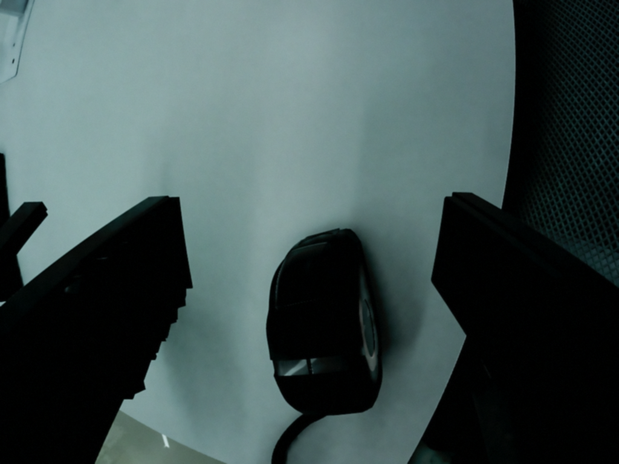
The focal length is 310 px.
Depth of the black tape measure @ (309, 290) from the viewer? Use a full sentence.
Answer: Judging by eye, the black tape measure @ (309, 290) is 12.8 centimetres from the camera.
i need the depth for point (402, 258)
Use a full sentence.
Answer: From where the picture was taken, point (402, 258) is about 18.4 centimetres away.
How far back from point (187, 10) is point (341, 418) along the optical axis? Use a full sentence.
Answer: Along the optical axis, point (341, 418) is offset behind point (187, 10) by 4.0 centimetres.
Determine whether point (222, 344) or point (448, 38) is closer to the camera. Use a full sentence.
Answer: Point (222, 344) and point (448, 38) differ in depth, and the closer of them is point (448, 38).
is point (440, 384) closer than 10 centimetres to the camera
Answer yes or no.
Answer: No.
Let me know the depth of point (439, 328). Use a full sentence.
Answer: The depth of point (439, 328) is 18.7 centimetres.
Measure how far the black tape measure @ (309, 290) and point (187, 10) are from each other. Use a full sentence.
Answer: Taking depth into account, the black tape measure @ (309, 290) and point (187, 10) are 22.6 centimetres apart.
